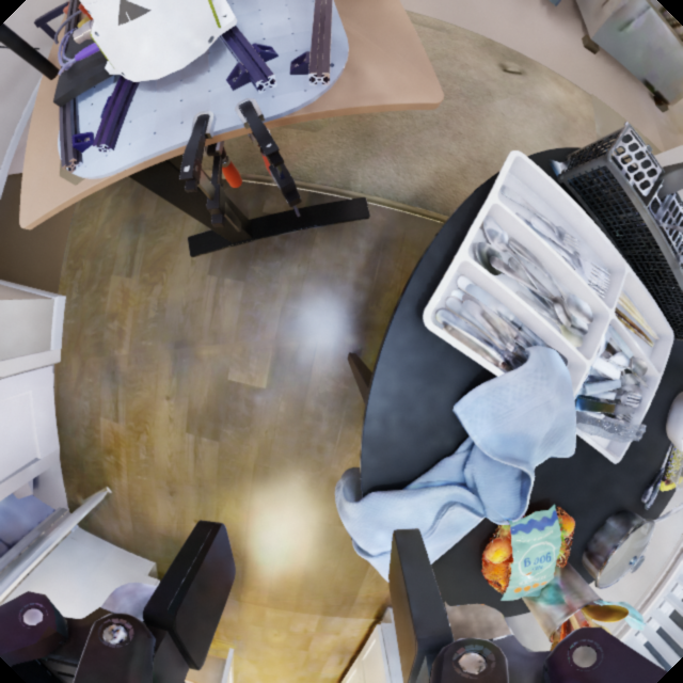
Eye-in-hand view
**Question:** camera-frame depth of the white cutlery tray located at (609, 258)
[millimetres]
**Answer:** around 385 millimetres

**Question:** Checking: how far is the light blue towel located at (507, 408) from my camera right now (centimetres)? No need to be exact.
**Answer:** around 37 centimetres

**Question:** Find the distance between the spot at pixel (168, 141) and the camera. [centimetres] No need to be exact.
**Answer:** around 31 centimetres

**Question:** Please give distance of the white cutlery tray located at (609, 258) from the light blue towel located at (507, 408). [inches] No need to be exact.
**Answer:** around 13 inches

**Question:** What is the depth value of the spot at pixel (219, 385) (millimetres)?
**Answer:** around 1137 millimetres

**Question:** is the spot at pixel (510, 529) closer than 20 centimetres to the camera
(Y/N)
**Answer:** N

